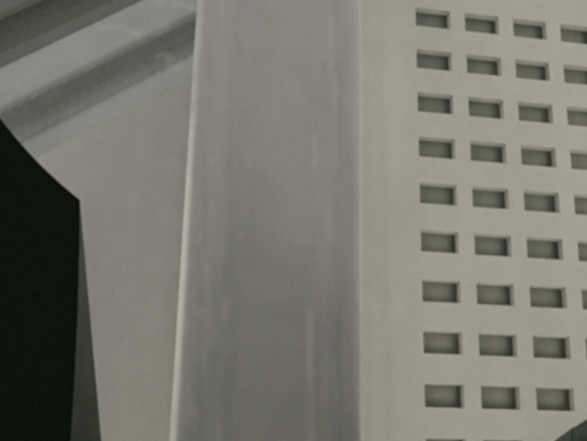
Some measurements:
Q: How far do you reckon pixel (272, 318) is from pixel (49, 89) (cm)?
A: 15.7
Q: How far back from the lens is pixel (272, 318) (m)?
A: 0.085
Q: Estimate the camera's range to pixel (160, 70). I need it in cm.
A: 23.0
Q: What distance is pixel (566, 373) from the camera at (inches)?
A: 7.9
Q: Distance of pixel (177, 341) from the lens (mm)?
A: 90
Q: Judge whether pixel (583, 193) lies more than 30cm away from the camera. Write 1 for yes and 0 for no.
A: 0
